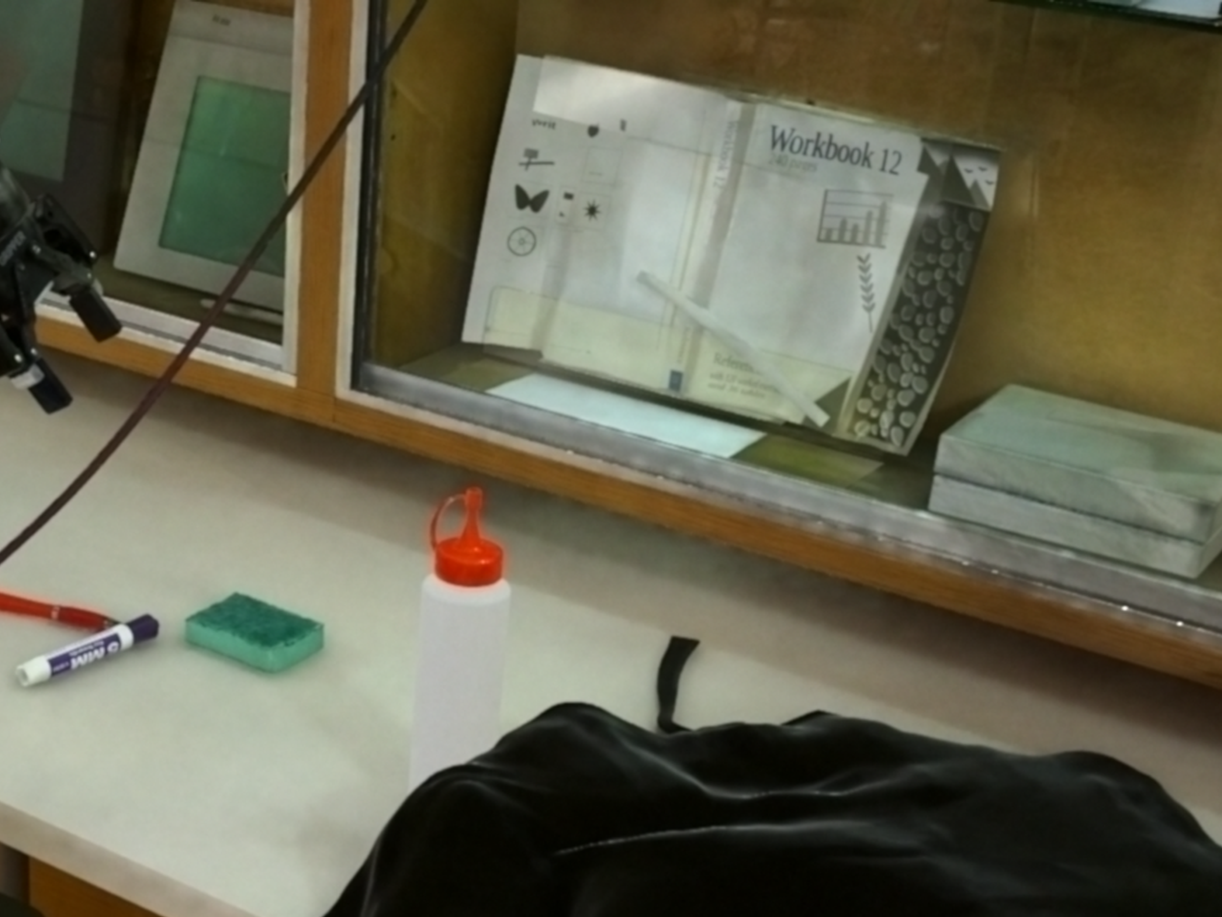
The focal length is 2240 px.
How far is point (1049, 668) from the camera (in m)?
1.623
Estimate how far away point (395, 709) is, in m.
1.514
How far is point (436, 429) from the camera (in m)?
1.720
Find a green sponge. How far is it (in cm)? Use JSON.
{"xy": [238, 630], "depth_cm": 156.3}
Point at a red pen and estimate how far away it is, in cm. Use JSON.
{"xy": [56, 613], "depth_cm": 160.1}
